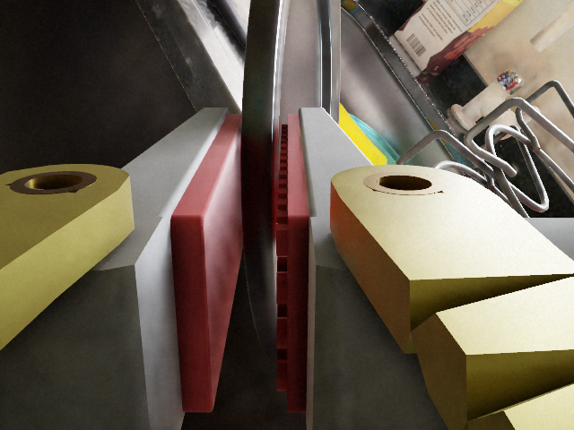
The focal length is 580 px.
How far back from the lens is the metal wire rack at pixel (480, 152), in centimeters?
32.3
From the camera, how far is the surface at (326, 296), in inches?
1.6
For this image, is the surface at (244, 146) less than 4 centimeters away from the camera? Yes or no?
No.
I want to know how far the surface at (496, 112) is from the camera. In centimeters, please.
30.4
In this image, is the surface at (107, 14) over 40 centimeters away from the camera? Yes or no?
Yes.
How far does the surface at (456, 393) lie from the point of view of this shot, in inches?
0.9
